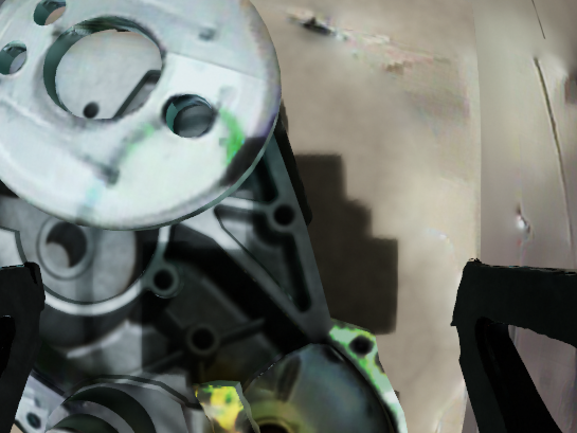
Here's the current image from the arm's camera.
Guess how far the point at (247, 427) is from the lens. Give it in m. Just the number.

0.186

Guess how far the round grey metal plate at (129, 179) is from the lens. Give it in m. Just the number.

0.187

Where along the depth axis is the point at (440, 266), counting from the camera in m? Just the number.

0.314

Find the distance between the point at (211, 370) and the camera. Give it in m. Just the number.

0.200

